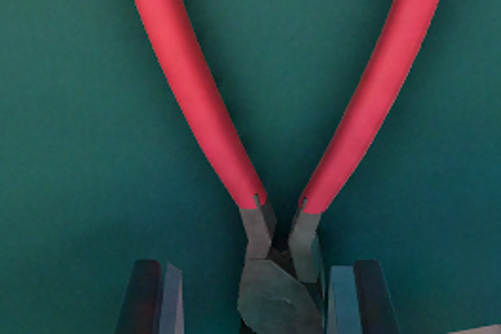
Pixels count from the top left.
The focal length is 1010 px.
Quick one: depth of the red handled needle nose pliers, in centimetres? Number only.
15.3
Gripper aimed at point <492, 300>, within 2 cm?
no
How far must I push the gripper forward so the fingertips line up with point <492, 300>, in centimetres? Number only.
1.1
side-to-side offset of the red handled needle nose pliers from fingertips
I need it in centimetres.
right 0.5
